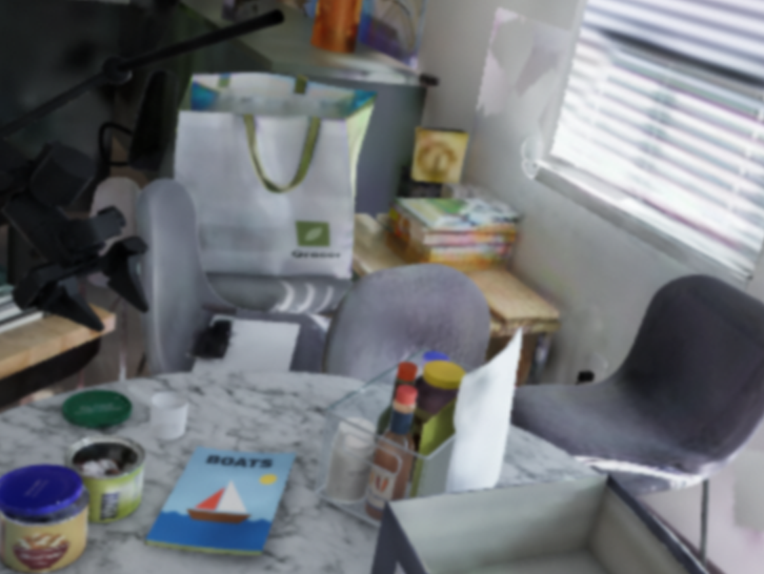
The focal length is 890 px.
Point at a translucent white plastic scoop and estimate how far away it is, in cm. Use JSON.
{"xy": [162, 418], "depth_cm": 116.7}
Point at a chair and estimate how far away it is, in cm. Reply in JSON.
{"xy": [667, 389], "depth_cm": 216.8}
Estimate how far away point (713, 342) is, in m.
2.110
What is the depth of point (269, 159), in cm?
228.4
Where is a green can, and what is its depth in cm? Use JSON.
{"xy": [96, 460], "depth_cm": 106.8}
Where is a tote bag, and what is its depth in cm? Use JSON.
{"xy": [277, 174], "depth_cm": 231.6}
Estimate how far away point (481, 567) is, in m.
1.075
